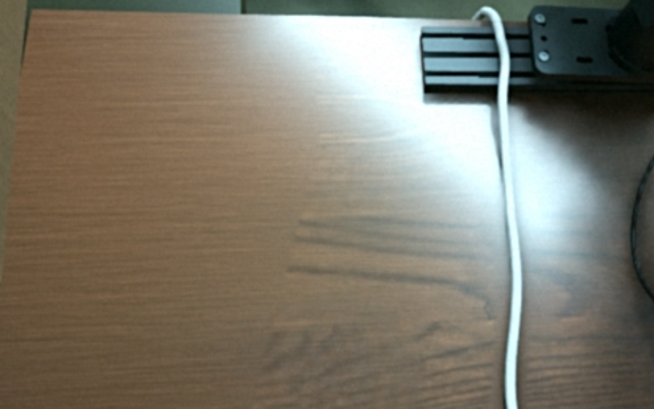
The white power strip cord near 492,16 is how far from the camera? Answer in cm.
59.9
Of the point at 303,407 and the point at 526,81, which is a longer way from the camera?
point at 526,81
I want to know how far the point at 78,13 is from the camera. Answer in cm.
62.6
